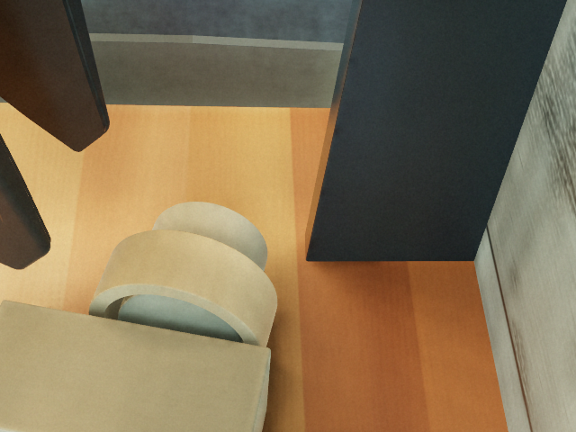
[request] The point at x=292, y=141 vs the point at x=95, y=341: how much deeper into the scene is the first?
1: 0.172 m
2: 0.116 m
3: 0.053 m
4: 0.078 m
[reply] 4
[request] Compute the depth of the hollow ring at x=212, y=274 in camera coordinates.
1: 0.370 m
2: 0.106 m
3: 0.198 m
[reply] 3
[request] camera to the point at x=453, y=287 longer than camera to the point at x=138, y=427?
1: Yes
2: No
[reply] 1
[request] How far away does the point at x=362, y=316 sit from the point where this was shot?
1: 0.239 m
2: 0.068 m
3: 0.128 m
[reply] 1
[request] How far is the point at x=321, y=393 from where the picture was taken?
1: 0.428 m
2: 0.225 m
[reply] 2
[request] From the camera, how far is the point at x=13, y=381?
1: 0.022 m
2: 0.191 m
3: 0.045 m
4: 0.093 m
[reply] 2
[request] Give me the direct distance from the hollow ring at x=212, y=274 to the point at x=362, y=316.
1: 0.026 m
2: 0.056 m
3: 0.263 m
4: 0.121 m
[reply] 2
